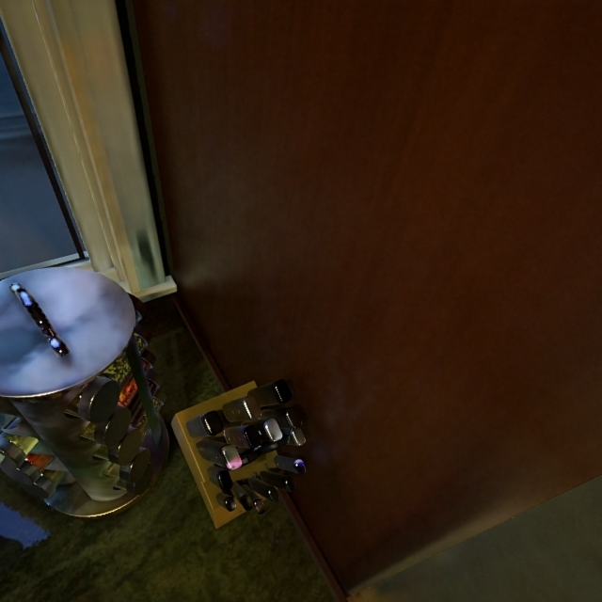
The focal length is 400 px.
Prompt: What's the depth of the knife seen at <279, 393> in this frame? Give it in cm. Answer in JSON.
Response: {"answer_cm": 41.1}

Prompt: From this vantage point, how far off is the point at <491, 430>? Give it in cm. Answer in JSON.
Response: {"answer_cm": 21.6}

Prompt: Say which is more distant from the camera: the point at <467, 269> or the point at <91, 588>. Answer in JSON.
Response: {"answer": "point at <91, 588>"}

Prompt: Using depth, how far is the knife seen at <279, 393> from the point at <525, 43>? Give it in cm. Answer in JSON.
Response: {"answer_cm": 34.3}

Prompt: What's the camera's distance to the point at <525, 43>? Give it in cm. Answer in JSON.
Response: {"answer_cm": 14.0}

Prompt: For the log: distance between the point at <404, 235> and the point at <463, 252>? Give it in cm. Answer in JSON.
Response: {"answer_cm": 3.8}

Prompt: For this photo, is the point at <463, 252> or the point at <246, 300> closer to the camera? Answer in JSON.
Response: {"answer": "point at <463, 252>"}

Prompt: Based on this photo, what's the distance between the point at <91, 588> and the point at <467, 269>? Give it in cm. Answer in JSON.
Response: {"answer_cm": 63.3}

